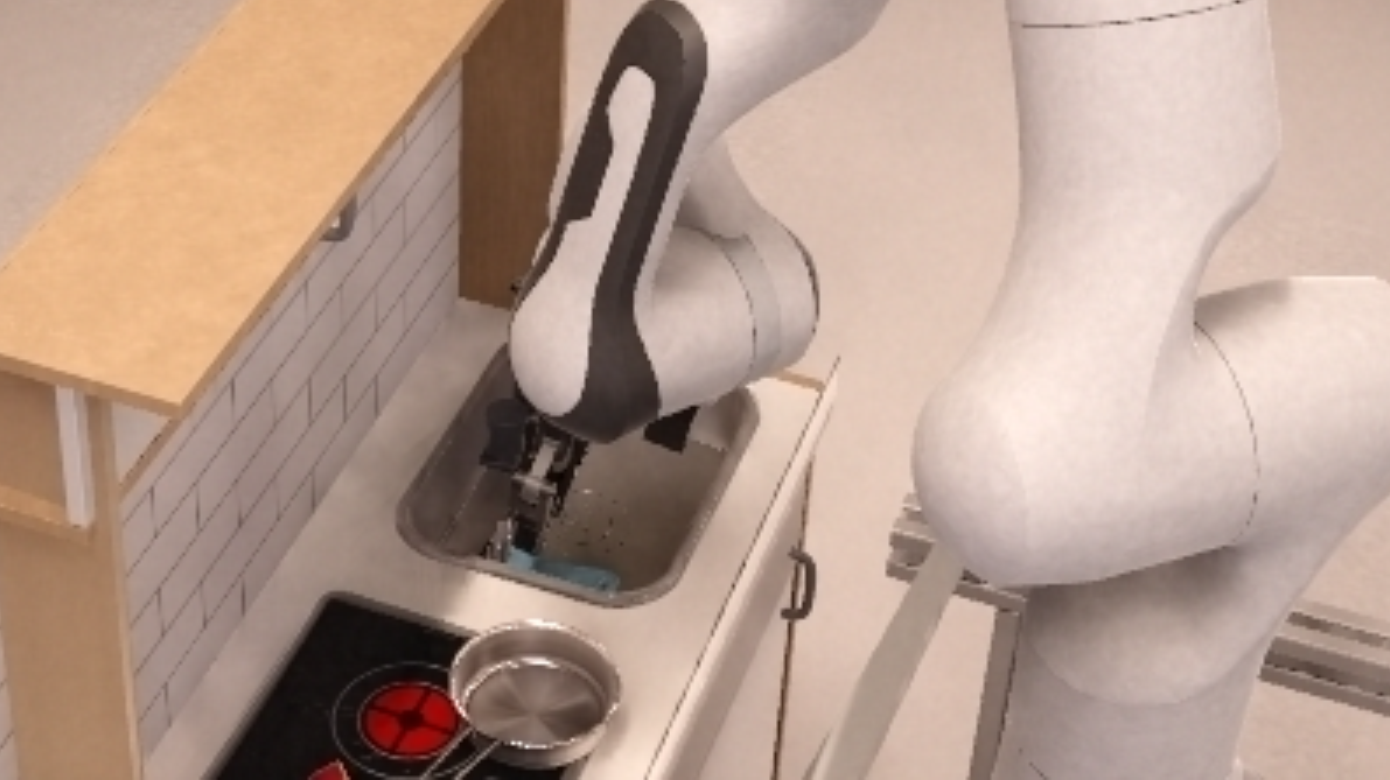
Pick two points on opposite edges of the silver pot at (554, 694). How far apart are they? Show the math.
Physical size ≈ 9.8 cm
Edges: (451, 699), (618, 699)
Size in pixels = 618 − 451 = 167 px
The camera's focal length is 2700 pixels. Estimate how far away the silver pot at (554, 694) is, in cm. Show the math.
Depth = focal length × physical size ÷ size in pixels = 2700 × 9.8 ÷ 167 = 158.4 cm
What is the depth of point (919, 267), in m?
2.824
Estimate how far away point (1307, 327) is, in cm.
118.8
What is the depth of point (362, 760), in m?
1.553
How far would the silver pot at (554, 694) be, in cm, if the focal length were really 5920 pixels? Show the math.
Depth = focal length × physical size ÷ size in pixels = 5920 × 9.8 ÷ 167 = 347.4 cm
